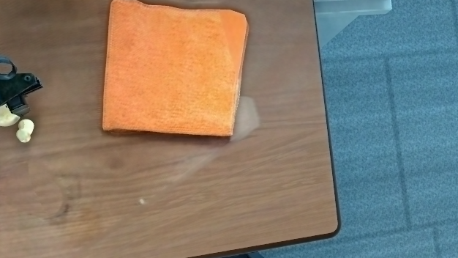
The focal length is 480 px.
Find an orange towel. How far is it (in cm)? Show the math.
Pixel: (163, 79)
Opposite edges: (106, 64), (241, 79)
Size in the image = √((241 − 106)² + (79 − 64)²) = 136 px
True size ≈ 15.2 cm
Depth = focal length × true size / size in the image = 480 × 15.2 / 136 = 53.6 cm
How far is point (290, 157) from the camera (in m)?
0.591
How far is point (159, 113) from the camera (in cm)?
55.1
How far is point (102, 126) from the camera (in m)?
0.539
